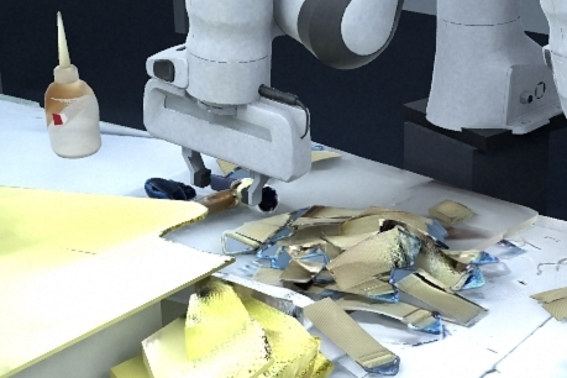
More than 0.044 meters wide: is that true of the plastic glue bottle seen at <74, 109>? yes
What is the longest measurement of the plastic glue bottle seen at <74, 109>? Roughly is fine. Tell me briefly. around 0.1 meters
